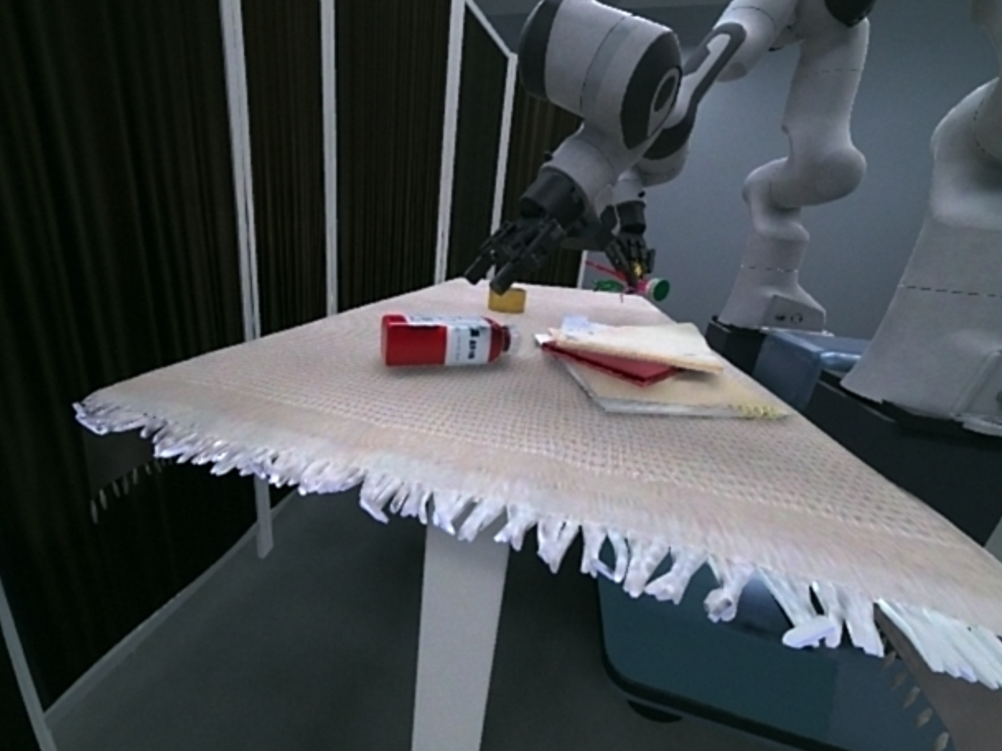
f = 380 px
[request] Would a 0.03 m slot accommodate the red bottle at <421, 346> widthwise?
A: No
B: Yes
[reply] A
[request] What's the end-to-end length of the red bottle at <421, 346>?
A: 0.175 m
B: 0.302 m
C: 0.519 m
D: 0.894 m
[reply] A
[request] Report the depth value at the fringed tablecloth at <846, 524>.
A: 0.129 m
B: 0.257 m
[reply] B
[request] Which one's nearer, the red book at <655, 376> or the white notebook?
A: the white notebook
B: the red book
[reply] B
